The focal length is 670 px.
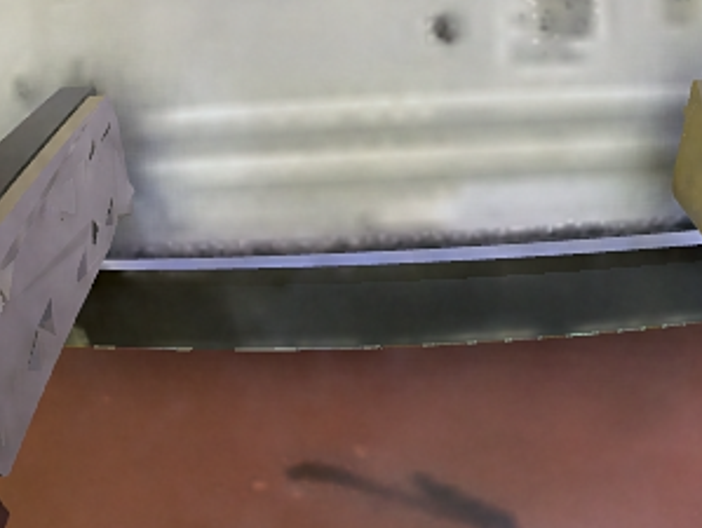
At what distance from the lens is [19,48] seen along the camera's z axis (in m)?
0.076

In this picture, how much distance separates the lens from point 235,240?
0.261 ft

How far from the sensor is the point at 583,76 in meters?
0.072

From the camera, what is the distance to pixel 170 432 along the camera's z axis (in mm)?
106

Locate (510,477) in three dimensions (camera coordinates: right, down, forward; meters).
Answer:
(0.025, 0.035, 0.103)

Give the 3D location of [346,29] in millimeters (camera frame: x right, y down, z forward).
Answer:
(-1, -27, 73)

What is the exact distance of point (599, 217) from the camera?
76mm

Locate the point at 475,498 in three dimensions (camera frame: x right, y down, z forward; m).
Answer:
(0.020, 0.039, 0.104)

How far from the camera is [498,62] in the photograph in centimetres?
7.3

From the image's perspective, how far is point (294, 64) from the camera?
0.075 meters

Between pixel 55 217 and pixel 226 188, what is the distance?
0.027 m

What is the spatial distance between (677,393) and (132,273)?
3.31 inches

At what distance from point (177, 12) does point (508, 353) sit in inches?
2.65

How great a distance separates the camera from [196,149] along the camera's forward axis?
0.254 ft

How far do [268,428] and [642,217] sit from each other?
0.211 feet

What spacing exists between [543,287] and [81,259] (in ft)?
0.166

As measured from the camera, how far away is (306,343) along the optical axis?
8.1cm
